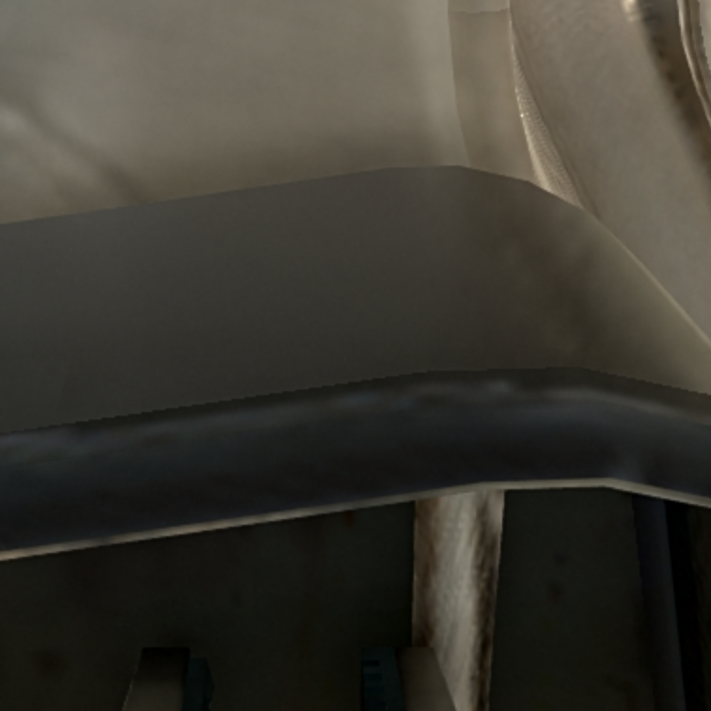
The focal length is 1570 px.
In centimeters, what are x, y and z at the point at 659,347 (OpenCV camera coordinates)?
(2.5, -0.1, 12.9)

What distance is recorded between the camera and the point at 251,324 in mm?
133

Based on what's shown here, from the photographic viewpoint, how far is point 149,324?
13.6cm

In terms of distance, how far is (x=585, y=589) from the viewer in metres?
0.20

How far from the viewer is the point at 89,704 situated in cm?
20.1

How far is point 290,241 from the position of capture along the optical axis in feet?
0.51

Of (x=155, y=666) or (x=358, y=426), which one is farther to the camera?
(x=155, y=666)

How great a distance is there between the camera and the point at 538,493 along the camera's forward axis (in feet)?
0.63

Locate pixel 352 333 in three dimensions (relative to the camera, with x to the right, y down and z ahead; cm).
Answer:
(0.0, -0.2, 12.8)

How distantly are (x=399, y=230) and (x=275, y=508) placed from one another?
56 mm

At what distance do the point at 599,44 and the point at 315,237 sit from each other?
193mm

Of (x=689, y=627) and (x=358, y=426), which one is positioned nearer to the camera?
(x=358, y=426)

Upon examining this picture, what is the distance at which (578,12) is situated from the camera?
0.33 meters

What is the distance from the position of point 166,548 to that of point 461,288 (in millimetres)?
72

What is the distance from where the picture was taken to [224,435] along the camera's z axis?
0.10m

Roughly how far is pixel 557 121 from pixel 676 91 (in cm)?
3.4

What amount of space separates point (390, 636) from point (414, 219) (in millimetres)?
65

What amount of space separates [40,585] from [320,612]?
0.114 ft

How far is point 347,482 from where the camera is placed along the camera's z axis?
0.335ft

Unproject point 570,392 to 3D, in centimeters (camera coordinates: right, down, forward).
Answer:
(1.4, 0.2, 10.4)
